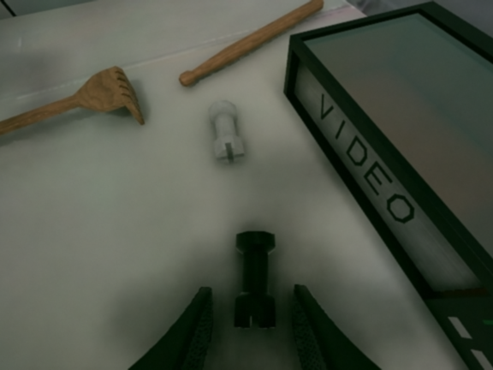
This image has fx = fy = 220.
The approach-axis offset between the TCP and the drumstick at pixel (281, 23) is 0.18 m.
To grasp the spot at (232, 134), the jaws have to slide left.
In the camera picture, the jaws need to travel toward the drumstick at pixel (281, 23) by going up.
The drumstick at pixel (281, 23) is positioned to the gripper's right.
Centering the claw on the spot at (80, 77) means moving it 0.17 m to the left and 0.13 m up.
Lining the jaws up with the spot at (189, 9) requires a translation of 0.08 m to the left and 0.23 m up.
